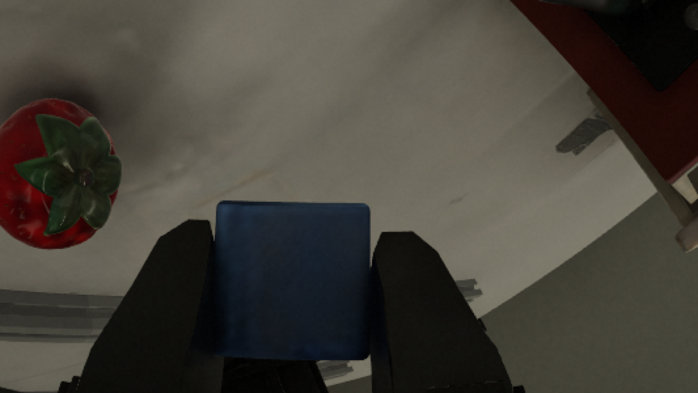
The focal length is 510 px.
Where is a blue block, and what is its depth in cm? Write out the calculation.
Location: (301, 312)
Edge pixels: (292, 201), (292, 360)
Apparent size = 360 - 201 = 159 px
True size ≈ 2.9 cm
Depth = focal length · true size / apparent size = 510 · 2.9 / 159 = 9.3 cm
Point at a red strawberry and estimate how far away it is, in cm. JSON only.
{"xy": [26, 181], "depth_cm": 10.7}
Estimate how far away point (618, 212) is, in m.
0.58
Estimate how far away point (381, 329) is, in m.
0.08
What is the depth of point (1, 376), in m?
0.29
